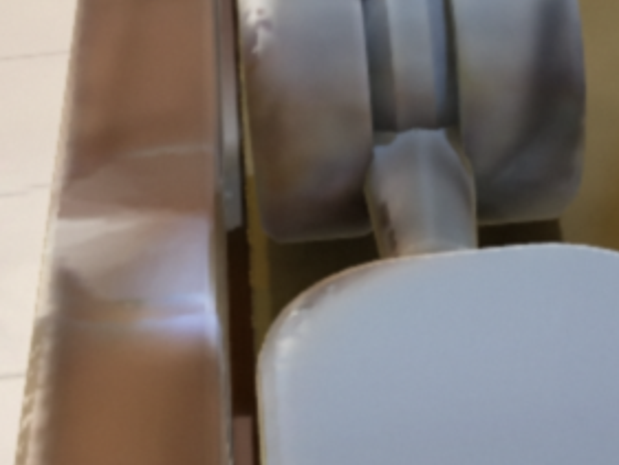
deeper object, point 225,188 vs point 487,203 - Point 225,188.
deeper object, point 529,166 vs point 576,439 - Point 529,166.
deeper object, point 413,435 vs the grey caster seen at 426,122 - The grey caster seen at 426,122.
